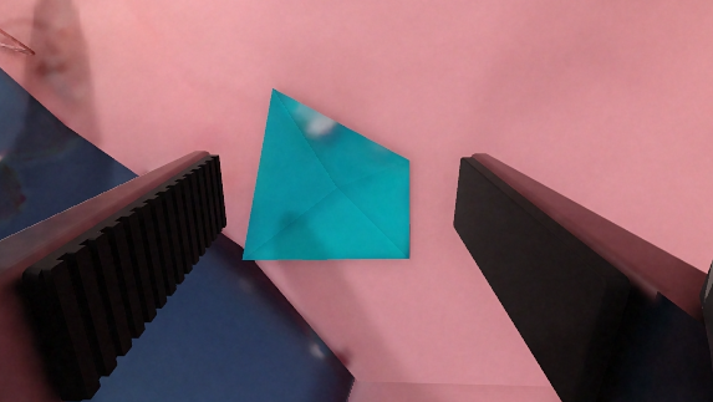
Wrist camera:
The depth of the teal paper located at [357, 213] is 0.14 m.
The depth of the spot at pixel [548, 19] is 0.15 m.
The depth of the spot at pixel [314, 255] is 0.14 m.
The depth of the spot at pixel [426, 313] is 0.14 m.
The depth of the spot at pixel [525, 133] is 0.14 m.
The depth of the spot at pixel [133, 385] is 0.13 m.
